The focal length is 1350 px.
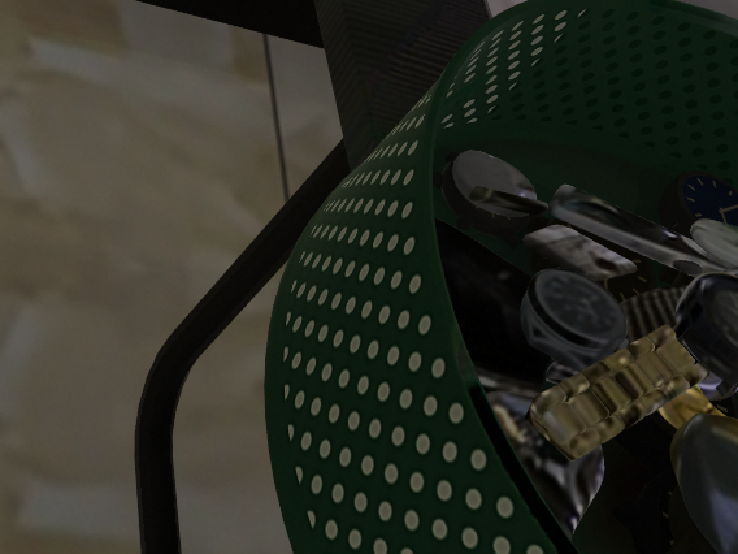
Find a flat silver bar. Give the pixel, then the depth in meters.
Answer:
(573, 200), 0.350 meters

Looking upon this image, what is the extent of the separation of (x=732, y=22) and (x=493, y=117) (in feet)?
0.229

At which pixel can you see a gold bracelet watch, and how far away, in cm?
(710,315), 31.9 cm

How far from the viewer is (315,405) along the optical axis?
267mm

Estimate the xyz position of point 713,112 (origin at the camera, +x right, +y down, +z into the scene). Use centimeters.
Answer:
(10.0, -4.8, 38.9)

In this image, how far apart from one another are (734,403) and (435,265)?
12.3 cm

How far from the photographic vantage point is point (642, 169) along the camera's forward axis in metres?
0.401

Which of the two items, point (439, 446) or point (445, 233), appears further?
point (445, 233)

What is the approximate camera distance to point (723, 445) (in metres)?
0.297

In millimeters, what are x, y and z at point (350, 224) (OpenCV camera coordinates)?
(-4, -11, 285)

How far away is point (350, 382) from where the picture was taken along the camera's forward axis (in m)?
0.260

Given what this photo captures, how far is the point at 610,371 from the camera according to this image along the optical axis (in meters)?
0.300

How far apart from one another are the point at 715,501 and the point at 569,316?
0.176ft

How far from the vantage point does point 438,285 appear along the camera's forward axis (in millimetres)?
245

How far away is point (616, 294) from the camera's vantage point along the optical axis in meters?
0.340

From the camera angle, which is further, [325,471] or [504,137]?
[504,137]

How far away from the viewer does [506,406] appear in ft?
0.971

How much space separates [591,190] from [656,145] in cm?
3.1
